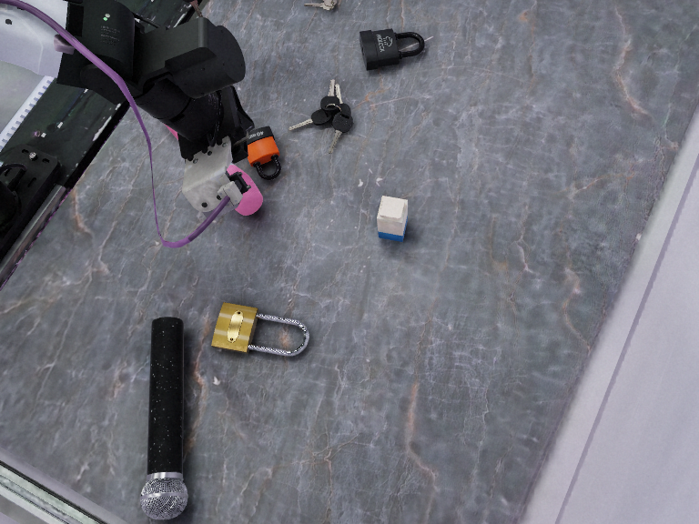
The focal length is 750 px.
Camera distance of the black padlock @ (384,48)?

Approximately 104.5 centimeters

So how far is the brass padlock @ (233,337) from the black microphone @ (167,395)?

Approximately 10.3 centimeters

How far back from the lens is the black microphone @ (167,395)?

Approximately 86.5 centimeters

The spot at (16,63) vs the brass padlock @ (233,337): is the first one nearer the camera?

Yes

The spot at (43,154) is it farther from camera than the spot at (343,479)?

Yes

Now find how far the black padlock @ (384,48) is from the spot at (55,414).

Approximately 64.2 centimeters

